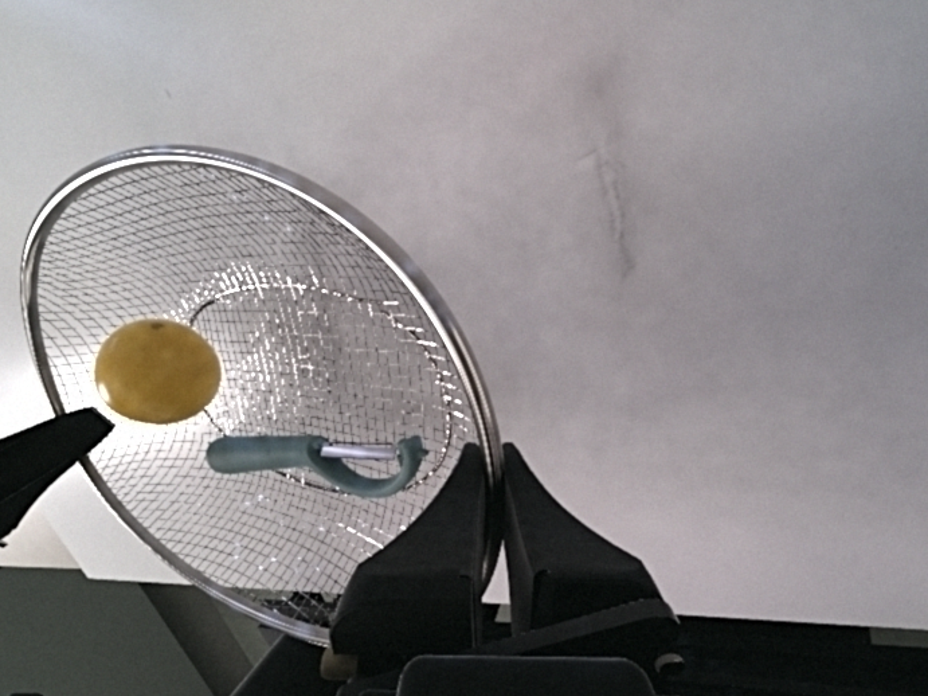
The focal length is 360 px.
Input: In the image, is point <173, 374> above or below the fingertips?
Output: Above
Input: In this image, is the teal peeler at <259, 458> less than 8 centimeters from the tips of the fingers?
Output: No
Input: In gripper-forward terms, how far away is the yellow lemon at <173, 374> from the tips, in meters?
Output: 0.071 meters
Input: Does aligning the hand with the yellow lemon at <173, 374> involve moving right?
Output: No
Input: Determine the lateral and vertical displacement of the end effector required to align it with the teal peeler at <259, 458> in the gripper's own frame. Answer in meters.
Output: Left 0.129 meters, down 0.044 meters
